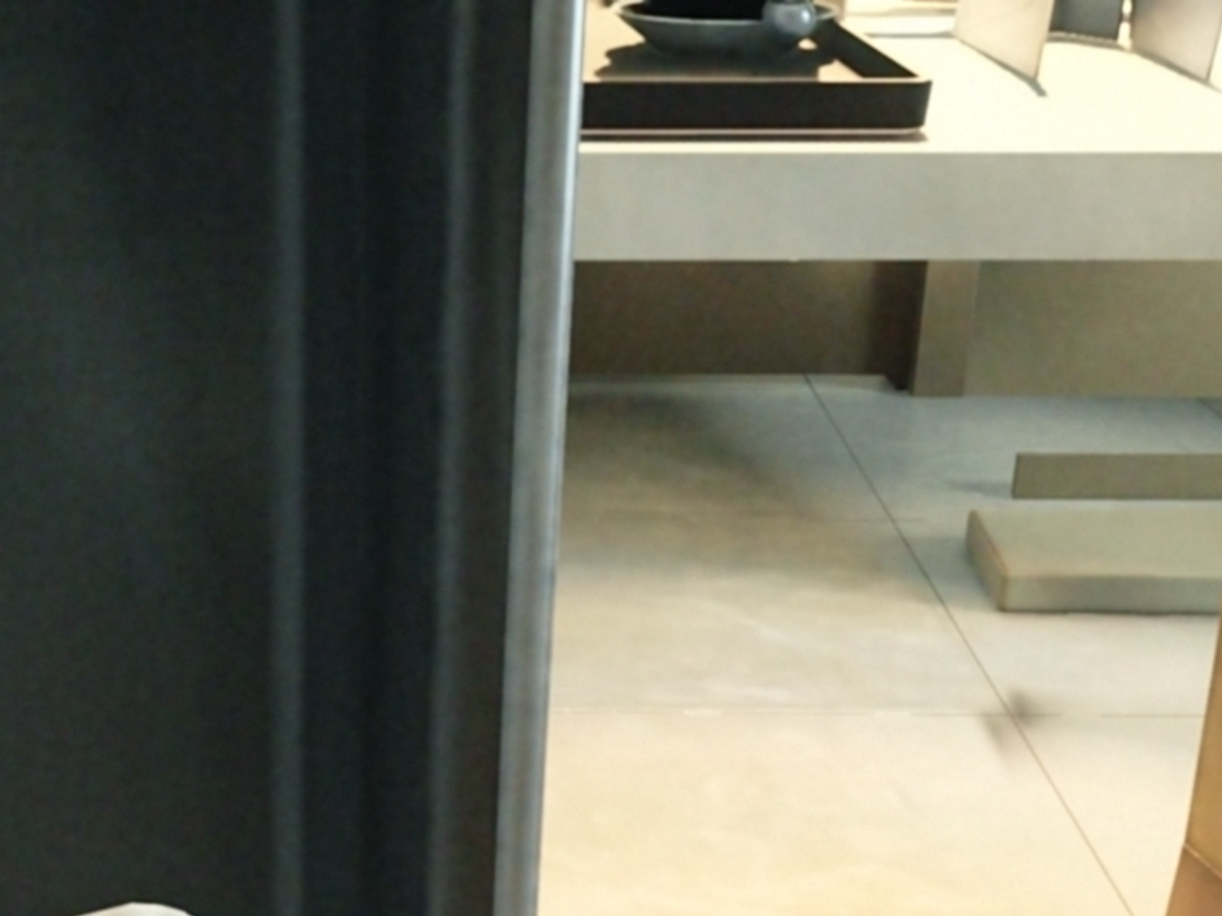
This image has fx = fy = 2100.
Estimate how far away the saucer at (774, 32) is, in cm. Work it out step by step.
Physical size ≈ 7.8 cm
Edge pixels: (633, 30), (818, 30)
Apparent size = 818 - 633 = 185 px
Distance = focal length · physical size / apparent size = 2100 · 7.8 / 185 = 88.5 cm
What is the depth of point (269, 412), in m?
0.130
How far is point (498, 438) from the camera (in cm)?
11.6
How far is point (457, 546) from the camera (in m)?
0.119
